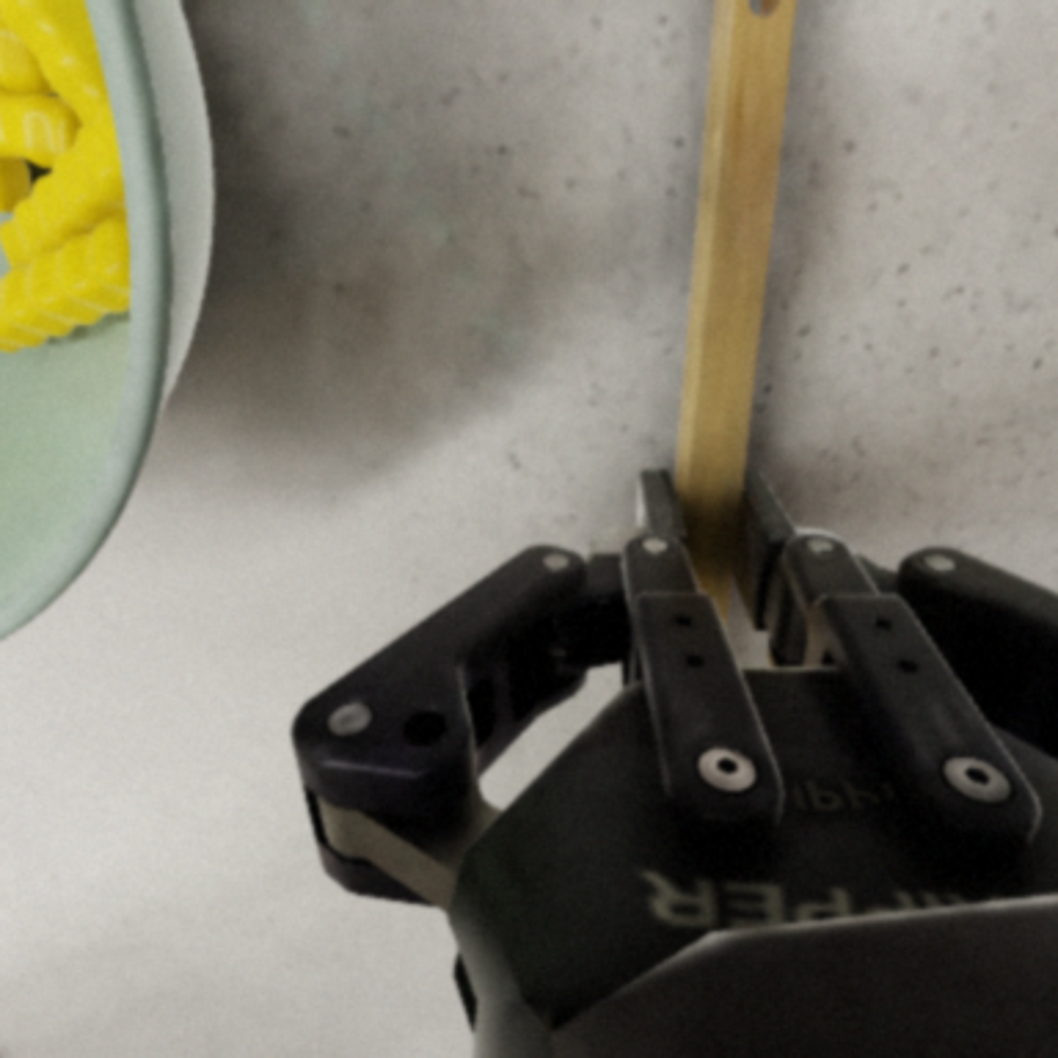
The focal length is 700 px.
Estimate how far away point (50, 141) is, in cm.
13.1
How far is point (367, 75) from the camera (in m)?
0.14
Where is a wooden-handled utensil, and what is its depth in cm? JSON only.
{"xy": [734, 337], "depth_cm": 13.7}
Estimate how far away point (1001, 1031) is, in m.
0.04
